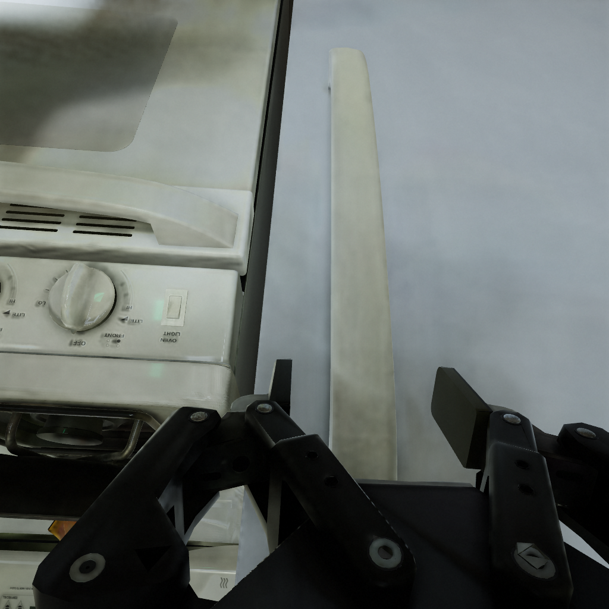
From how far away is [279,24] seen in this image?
0.619 metres

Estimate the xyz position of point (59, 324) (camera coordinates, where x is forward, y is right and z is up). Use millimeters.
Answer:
(300, -186, -15)

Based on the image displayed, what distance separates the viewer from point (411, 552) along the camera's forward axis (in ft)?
0.220

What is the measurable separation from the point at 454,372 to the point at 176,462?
0.355 feet

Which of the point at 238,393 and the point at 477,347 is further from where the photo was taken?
the point at 238,393

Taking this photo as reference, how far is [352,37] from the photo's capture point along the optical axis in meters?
0.393

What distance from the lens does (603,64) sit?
0.398 m

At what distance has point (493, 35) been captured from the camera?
16.24 inches

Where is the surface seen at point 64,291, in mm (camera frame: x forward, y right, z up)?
(286, -173, 10)

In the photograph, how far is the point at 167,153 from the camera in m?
0.400

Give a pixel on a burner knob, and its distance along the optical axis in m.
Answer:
[77,305], 0.295 m

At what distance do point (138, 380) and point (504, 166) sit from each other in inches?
12.79

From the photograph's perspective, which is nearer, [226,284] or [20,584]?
[226,284]

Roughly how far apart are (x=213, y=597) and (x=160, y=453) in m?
0.732

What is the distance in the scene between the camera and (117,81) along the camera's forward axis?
0.456m

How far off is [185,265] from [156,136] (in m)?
0.159

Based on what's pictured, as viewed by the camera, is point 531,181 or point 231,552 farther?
point 231,552

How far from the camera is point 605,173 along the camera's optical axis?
31.4 centimetres

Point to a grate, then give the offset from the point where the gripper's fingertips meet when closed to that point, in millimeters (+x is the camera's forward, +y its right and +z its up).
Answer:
(11, 408), offset (161, -268, -55)
